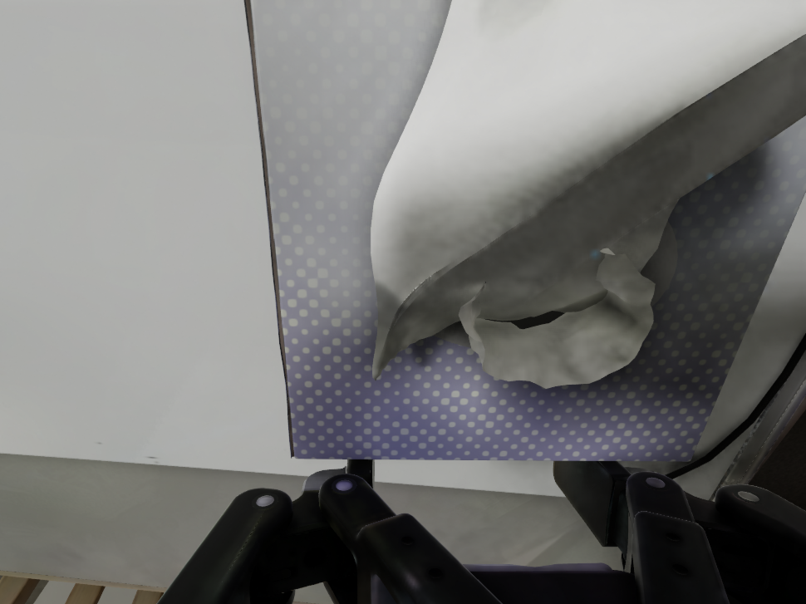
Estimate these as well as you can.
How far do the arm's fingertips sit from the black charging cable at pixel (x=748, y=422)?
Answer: 0.229 metres
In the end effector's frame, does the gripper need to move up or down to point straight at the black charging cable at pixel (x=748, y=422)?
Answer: down
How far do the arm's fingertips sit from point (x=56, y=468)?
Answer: 0.294 metres
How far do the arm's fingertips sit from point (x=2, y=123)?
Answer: 0.245 metres
